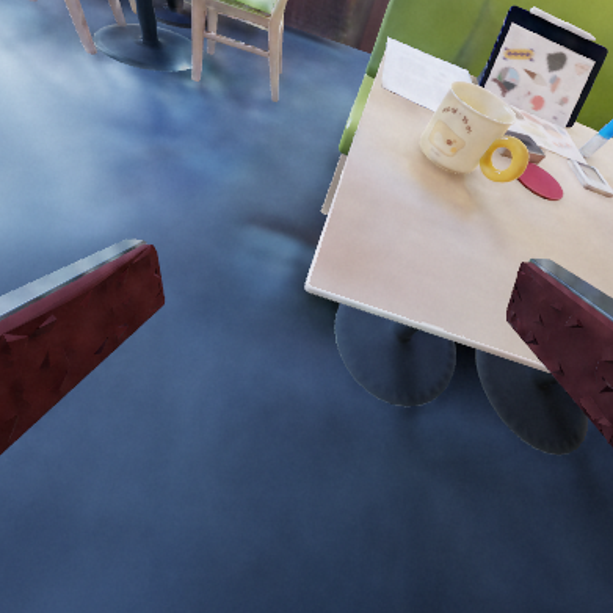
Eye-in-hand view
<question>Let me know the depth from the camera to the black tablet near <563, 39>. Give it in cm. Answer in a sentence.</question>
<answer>Along the camera's viewing axis, the black tablet near <563, 39> is 44.3 cm out.</answer>
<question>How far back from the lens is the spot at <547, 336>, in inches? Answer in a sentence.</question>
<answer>From the viewpoint of this photo, the spot at <547, 336> is 2.2 in away.</answer>
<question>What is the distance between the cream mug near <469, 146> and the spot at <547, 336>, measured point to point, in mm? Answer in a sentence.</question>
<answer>The estimated distance from the spot at <547, 336> to the cream mug near <469, 146> is 373 mm.</answer>
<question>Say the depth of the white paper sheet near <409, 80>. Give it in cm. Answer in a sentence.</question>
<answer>The white paper sheet near <409, 80> has a depth from the camera of 46.1 cm.</answer>
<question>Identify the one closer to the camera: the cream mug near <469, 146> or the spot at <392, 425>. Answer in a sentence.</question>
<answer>In this photo, of the cream mug near <469, 146> and the spot at <392, 425>, the one closer to the camera is the cream mug near <469, 146>.</answer>
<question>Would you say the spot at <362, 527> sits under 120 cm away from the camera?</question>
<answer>yes</answer>
